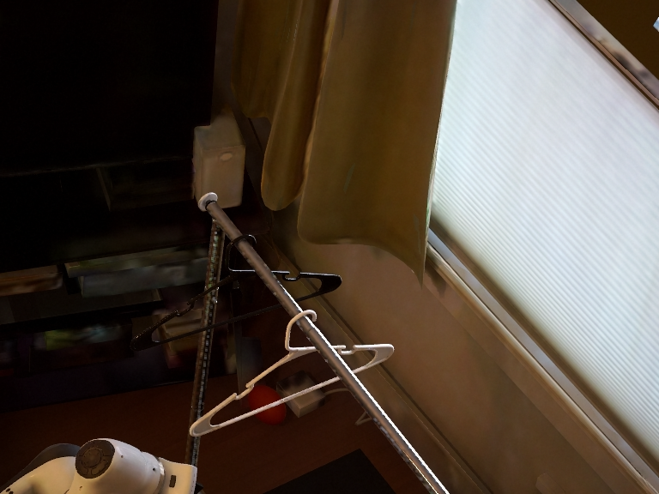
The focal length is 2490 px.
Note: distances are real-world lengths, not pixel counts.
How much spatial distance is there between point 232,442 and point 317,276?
1665 millimetres

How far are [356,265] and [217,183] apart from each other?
1.501 ft

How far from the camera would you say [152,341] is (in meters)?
4.464

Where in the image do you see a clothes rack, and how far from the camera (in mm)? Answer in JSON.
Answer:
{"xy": [350, 380], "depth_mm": 4172}

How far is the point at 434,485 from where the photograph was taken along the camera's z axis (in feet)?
13.254

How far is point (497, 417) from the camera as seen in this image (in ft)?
18.989

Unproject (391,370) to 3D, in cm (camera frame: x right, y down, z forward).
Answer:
(15.4, 30.6, 615.1)

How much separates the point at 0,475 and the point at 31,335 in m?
0.349

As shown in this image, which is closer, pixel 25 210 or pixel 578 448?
pixel 578 448

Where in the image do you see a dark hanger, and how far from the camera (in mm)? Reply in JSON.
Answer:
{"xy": [142, 339], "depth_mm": 4447}

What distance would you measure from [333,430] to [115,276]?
26.59 inches

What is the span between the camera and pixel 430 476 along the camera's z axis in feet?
13.290

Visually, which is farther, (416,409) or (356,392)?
(416,409)

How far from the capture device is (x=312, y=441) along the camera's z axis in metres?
6.158

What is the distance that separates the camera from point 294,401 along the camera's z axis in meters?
6.189

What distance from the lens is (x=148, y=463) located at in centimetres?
410.2

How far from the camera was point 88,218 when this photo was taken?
586.4 centimetres

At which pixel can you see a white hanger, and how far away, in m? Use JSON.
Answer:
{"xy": [202, 428], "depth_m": 4.342}

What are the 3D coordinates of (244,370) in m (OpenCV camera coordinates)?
(-0.211, 0.306, 6.148)

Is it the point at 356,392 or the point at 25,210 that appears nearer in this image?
the point at 356,392
